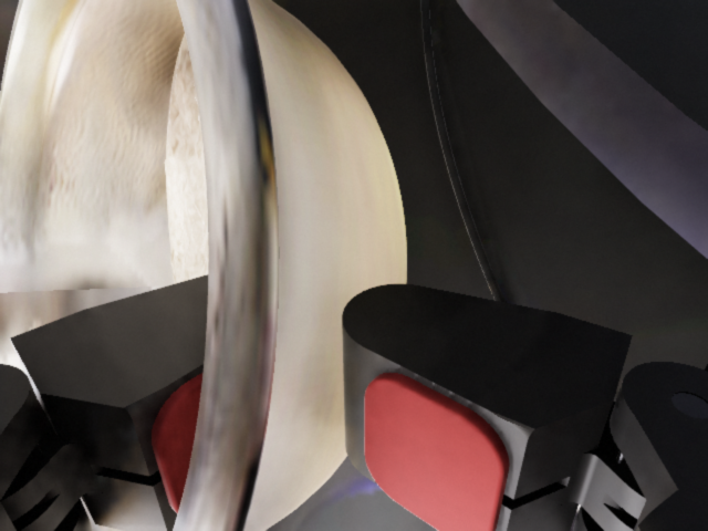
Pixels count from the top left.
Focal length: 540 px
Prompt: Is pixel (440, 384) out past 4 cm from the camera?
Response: yes

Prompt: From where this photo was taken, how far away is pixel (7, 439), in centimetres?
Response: 8.5 cm

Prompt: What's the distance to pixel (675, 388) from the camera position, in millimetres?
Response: 91 mm

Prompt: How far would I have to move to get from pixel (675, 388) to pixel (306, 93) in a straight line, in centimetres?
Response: 9.5 cm

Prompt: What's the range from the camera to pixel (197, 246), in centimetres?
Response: 21.8 cm

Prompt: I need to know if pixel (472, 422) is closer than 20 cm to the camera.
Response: yes

